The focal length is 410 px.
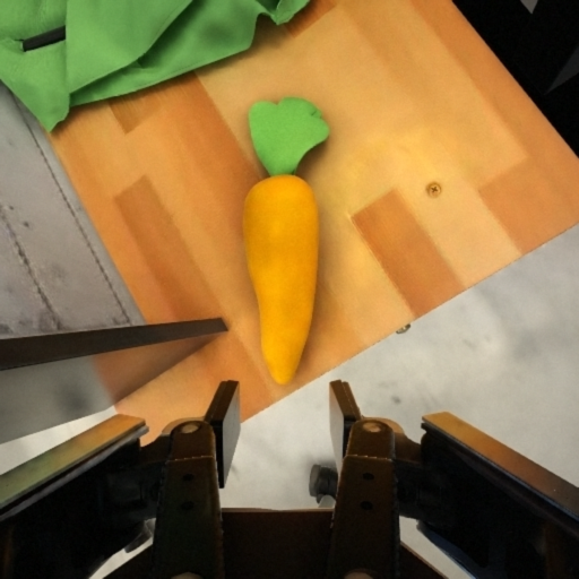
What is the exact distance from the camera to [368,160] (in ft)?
0.738

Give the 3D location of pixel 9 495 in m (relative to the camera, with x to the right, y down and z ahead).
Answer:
(-0.054, 0.040, 0.079)

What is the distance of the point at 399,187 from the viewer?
220 mm

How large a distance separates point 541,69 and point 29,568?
0.757 meters

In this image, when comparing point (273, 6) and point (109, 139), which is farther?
point (109, 139)

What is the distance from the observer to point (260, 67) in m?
0.244

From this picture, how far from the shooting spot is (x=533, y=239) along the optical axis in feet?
0.663

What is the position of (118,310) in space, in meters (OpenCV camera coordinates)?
(-0.100, 0.012, 0.241)

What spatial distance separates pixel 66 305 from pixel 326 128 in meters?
0.166

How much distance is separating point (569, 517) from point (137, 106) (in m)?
0.289

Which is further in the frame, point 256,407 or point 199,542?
point 256,407

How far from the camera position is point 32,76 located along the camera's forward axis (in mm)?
259

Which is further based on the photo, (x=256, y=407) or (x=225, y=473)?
(x=256, y=407)

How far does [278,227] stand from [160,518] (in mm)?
144

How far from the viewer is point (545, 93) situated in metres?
0.620

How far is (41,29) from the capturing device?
27.2 cm

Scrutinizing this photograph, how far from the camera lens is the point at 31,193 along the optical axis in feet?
0.771
